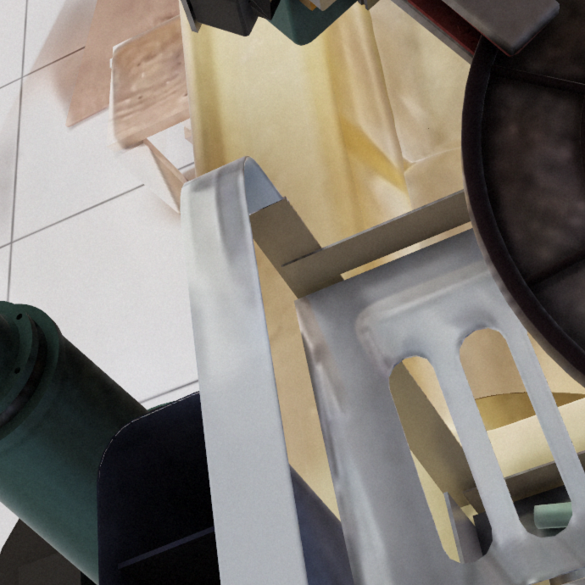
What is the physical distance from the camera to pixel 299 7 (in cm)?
43.2

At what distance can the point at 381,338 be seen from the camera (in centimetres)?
50.3

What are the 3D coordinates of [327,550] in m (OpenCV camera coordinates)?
(0.012, 0.091, 0.473)

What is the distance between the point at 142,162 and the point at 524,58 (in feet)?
5.553

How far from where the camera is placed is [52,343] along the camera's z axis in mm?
1176

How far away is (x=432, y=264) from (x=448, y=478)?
176mm

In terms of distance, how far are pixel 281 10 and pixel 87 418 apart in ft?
2.661

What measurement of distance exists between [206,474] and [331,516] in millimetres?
50

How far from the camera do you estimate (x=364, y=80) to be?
0.976 metres

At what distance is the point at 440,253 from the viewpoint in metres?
0.509

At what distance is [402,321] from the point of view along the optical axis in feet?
1.648

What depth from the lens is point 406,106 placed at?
98.3 centimetres

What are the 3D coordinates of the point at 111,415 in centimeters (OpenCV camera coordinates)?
(-16.8, 11.4, 122.8)

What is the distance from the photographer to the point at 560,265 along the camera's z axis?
340 millimetres

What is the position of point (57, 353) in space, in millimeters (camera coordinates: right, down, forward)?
(-208, 54, 1167)

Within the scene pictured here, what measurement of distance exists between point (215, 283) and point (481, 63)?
0.117 meters

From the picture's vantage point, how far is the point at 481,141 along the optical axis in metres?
0.356
